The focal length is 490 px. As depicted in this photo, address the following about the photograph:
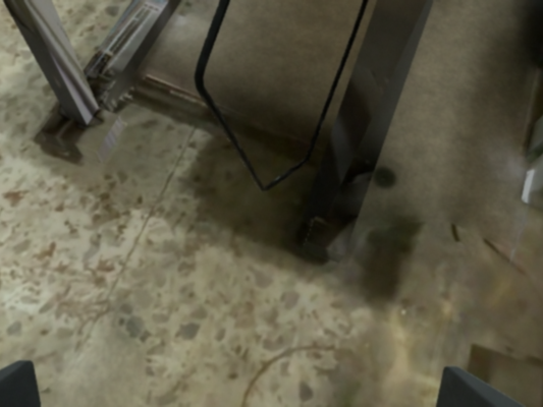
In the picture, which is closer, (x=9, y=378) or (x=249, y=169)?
(x=9, y=378)

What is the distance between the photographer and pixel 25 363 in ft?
0.332

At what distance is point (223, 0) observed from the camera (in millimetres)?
339

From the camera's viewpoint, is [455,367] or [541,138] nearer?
[455,367]

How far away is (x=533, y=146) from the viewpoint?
1.109m

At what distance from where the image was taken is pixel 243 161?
502 millimetres

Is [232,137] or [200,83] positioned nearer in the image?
[200,83]

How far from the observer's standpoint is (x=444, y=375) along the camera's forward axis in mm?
107

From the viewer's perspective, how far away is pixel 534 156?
1111 mm

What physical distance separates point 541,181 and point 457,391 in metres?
1.065

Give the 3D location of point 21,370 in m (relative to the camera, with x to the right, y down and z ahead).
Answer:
(-0.051, 0.034, 0.099)

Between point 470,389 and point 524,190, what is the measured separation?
44.40 inches

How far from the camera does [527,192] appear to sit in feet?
3.518

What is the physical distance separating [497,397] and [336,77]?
717mm

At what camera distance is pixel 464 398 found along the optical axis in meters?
0.097

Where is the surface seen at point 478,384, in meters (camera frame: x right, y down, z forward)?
(0.040, 0.035, 0.096)

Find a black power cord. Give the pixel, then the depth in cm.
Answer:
[211, 104], 38.4 cm

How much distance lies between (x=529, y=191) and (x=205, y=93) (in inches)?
36.41
